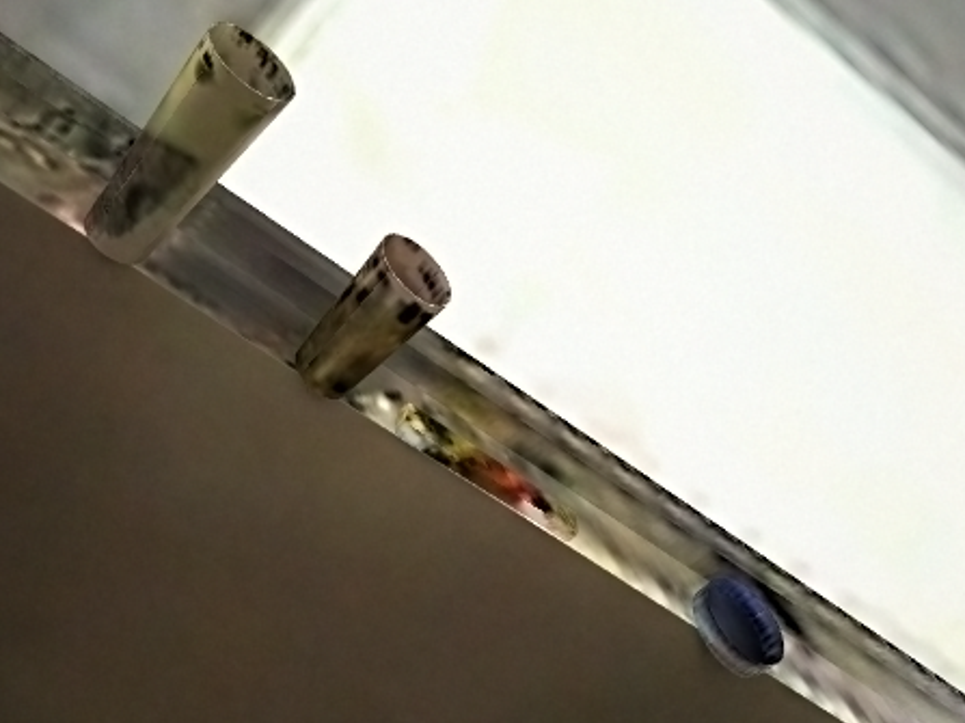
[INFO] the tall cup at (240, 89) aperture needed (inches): 2.2
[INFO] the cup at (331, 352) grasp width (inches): 2.2
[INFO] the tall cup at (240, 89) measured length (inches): 7.0
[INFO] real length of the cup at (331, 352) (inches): 5.0
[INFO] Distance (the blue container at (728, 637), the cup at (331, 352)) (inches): 17.7
